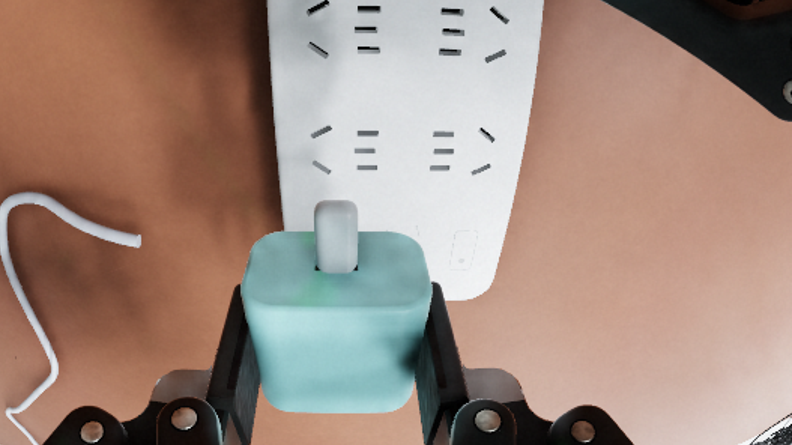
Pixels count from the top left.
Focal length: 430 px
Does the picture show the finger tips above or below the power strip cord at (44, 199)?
Below.
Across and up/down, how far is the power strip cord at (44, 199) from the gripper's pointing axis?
151 millimetres to the left, then 15 millimetres down.
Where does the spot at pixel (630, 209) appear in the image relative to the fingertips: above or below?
Above.
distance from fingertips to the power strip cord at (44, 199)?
169 millimetres.
